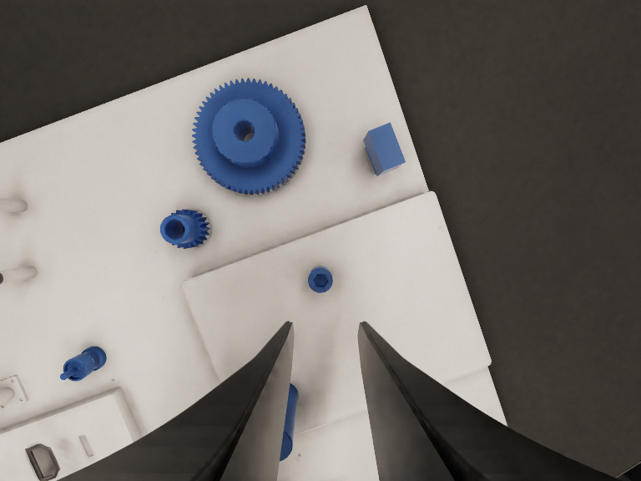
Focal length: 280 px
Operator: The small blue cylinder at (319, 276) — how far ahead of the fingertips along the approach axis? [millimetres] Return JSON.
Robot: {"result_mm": 33}
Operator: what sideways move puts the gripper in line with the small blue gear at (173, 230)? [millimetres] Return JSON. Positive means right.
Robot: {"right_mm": -84}
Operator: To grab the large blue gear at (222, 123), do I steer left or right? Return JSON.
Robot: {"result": "left"}
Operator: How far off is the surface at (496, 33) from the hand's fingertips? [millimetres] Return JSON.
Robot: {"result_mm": 197}
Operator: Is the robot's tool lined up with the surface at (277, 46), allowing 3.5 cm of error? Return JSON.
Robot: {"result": false}
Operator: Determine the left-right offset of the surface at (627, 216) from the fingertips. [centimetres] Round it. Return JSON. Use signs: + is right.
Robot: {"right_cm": 19}
